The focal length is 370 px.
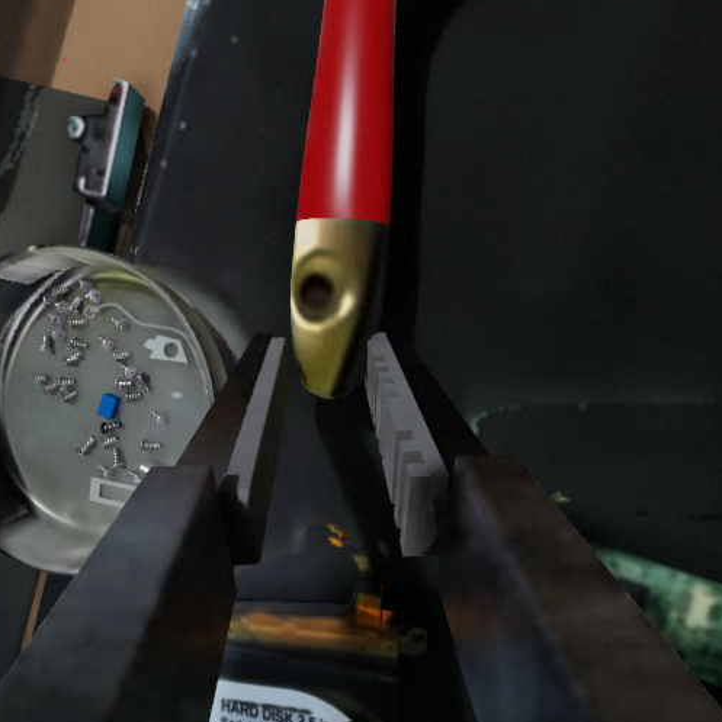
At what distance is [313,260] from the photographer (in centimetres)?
7.2

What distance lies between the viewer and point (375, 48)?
0.220 feet

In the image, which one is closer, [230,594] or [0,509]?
[230,594]

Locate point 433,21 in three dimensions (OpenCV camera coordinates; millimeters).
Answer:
(18, -91, 99)

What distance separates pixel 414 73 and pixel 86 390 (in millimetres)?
133

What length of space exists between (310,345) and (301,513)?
0.201ft

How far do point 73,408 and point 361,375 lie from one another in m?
0.098

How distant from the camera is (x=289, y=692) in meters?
0.101

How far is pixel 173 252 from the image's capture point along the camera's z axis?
0.353 ft

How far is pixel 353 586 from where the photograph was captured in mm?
109

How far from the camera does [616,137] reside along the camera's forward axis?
9.8 centimetres

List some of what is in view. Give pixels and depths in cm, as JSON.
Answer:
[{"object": "red paintbrush", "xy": [343, 196], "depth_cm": 7.0}]

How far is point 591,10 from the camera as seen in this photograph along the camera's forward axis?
0.097 m

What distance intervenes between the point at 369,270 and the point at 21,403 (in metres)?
0.123

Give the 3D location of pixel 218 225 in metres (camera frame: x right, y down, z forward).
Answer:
(-0.043, -0.041, 0.106)

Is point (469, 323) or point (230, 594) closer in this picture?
point (230, 594)

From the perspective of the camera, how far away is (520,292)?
0.333ft
